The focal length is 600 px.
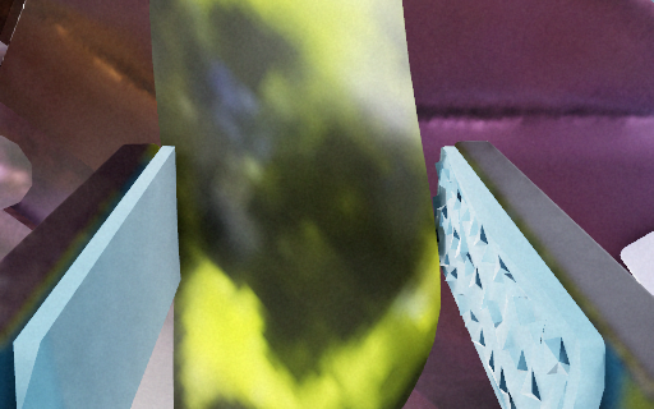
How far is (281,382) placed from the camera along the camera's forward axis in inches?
3.75

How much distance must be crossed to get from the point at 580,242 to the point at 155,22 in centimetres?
7.0

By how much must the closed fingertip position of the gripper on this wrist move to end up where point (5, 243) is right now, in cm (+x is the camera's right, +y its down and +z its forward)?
(-13.6, 1.8, 16.1)

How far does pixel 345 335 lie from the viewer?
94mm

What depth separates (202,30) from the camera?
9.2cm

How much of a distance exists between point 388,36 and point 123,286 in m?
0.06

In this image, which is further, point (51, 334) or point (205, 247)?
point (205, 247)

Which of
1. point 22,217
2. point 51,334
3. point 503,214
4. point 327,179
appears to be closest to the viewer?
point 51,334

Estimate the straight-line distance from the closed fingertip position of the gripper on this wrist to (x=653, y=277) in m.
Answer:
0.14

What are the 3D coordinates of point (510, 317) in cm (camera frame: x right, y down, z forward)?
(1.9, 1.2, 6.1)

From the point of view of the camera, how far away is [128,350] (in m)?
0.07

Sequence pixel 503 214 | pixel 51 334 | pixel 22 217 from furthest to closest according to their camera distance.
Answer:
1. pixel 22 217
2. pixel 503 214
3. pixel 51 334

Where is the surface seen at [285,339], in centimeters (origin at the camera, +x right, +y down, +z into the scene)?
(-0.7, 2.1, 9.4)

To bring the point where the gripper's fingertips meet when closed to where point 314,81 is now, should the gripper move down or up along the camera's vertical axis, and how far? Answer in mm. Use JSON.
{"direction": "up", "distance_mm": 18}

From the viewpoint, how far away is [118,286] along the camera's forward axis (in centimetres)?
6.3

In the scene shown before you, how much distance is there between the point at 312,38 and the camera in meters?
0.09

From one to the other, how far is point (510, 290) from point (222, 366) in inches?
2.06

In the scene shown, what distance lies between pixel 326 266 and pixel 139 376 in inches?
1.27

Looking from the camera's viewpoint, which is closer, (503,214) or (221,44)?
(503,214)

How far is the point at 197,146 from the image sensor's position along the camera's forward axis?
9.0 centimetres

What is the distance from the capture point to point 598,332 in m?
0.05

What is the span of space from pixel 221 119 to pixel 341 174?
20mm

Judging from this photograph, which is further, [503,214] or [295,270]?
[295,270]

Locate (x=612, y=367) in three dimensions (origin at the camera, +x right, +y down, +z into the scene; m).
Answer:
(0.022, 0.012, 0.045)

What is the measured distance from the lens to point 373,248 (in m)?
0.09

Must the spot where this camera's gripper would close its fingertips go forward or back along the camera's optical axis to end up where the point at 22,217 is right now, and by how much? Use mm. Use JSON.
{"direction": "forward", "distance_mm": 159}

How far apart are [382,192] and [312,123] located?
0.048ft
